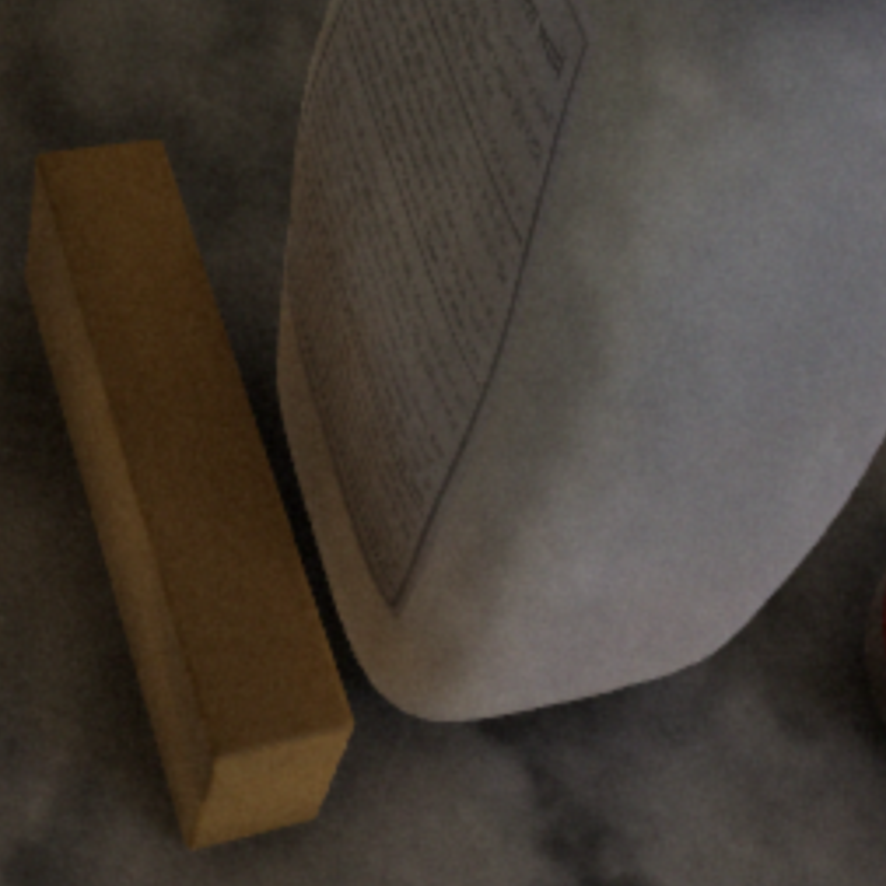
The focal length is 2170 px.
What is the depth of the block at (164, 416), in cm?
24.3
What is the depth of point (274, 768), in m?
0.216
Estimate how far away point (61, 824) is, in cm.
22.7
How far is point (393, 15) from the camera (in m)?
0.196
